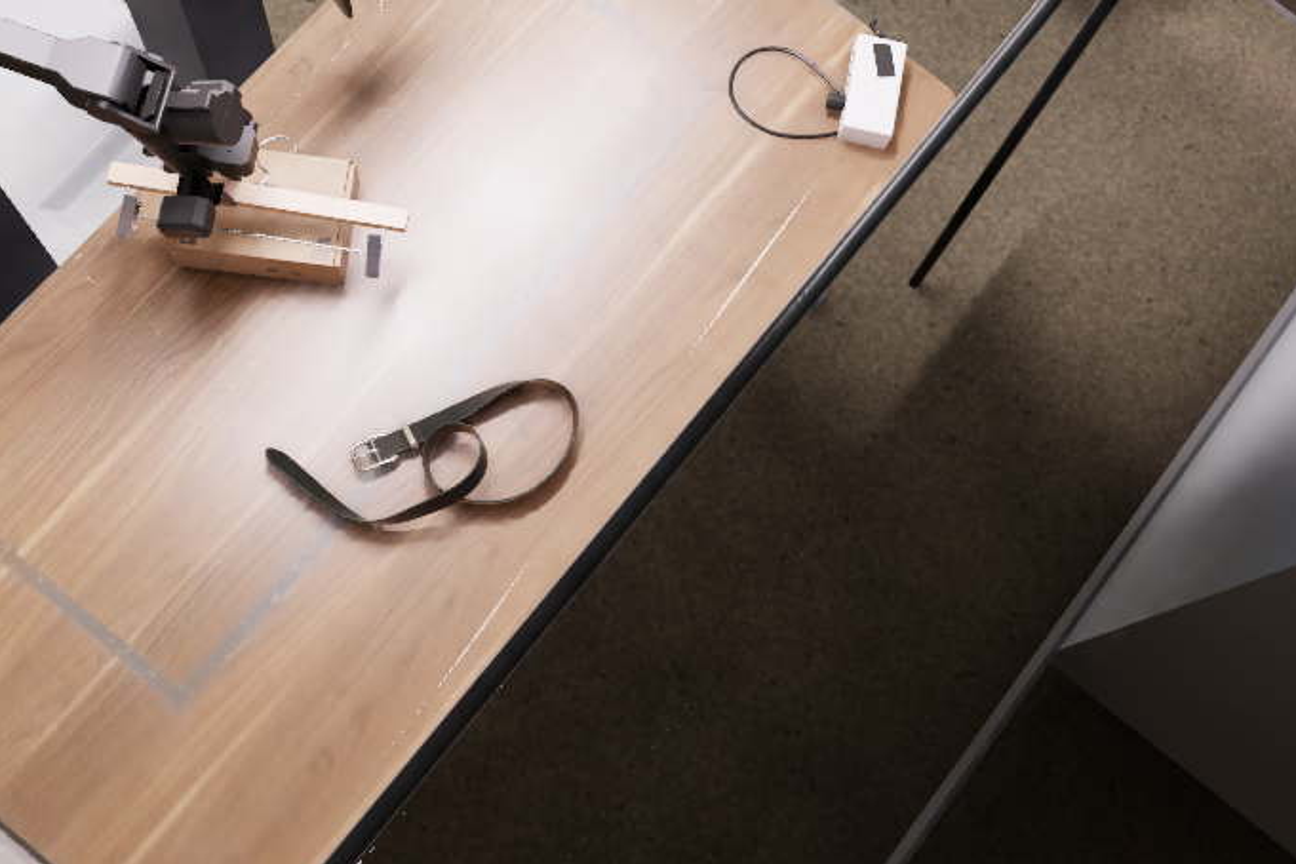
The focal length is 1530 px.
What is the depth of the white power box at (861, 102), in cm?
205.9
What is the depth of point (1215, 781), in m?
2.681
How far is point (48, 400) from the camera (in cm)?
184.4
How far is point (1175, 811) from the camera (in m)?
2.715
